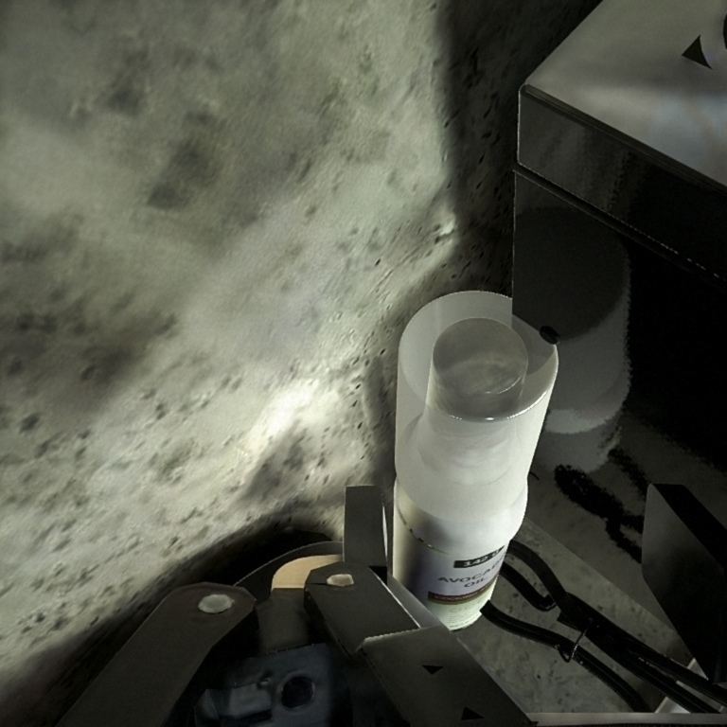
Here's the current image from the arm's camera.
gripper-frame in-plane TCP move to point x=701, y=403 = 6.1 cm right, 1.2 cm up.
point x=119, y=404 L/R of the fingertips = Left.
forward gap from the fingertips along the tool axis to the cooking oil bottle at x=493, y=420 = 6.8 cm.
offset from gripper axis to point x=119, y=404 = 8.3 cm left, 2.5 cm up.
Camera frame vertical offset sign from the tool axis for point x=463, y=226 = Up.
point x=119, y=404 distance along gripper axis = 0.7 cm.
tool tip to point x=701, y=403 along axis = 4.8 cm.
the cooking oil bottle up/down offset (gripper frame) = 0.1 cm up.
